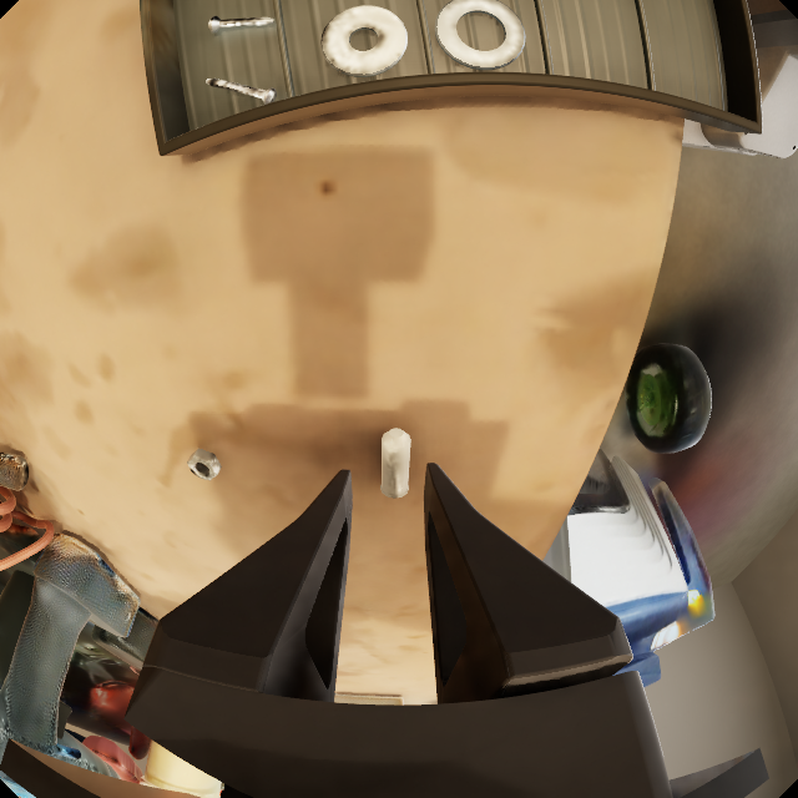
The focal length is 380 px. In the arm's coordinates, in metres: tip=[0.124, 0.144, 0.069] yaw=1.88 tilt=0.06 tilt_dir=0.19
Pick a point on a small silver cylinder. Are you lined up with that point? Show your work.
Small silver cylinder: pixel (397, 485)
Spot straight below the gripper: (388, 468)
Error right in the image ≈ 0.003 m
Error up in the image ≈ -0.007 m
Image right, in the arm's axes = (cos(yaw), sin(yaw)) = (cos(1.88), sin(1.88)) = (-0.304, 0.953)
Image up, in the arm's axes = (-sin(yaw), cos(yaw)) = (-0.953, -0.304)
Move = error right × image right + error up × image up = 0.003 × (-0.304, 0.953) + (-0.007) × (-0.953, -0.304) = (0.006, 0.005) m
New position = tip + move = (0.124, 0.144) + (0.006, 0.005) = (0.130, 0.149) m
Length of the move = √(0.006² + 0.005²) = 0.008 m
Lined up (within 0.02 m)? 0.008 < 0.02, so yes
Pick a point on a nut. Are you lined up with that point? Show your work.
Nut: pixel (201, 455)
Spot straight below the gripper: (388, 468)
Error right in the image ≈ -0.068 m
Error up in the image ≈ -0.003 m
Image right, in the arm's axes = (cos(yaw), sin(yaw)) = (cos(1.88), sin(1.88)) = (-0.304, 0.953)
Image up, in the arm's axes = (-sin(yaw), cos(yaw)) = (-0.953, -0.304)
Move = error right × image right + error up × image up = -0.068 × (-0.304, 0.953) + (-0.003) × (-0.953, -0.304) = (0.024, -0.064) m
New position = tip + move = (0.124, 0.144) + (0.024, -0.064) = (0.148, 0.080) m
Length of the move = √(0.024² + (-0.064)²) = 0.068 m
Lined up (within 0.02 m)? 0.068 ≥ 0.02, so no
